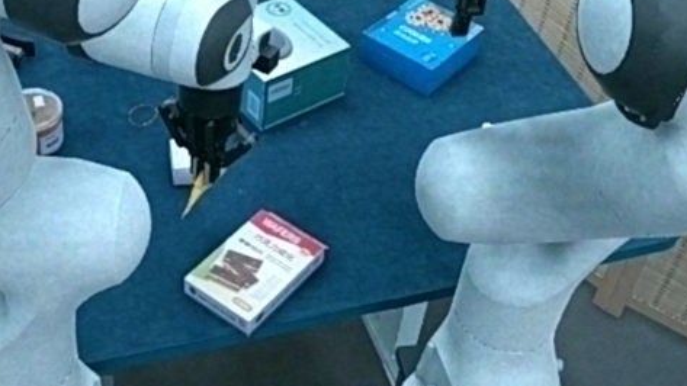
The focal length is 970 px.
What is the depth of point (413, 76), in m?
1.538
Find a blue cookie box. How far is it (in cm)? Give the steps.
Pixel: (417, 42)
Opposite edges: (377, 23), (463, 65)
Size in the image = √((463 - 377)² + (65 - 23)²) = 96 px
Physical size ≈ 15.9 cm
Distance from the camera = focal length · physical size / size in the image = 970 · 15.9 / 96 = 160.7 cm
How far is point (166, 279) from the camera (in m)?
1.207
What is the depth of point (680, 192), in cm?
63.2
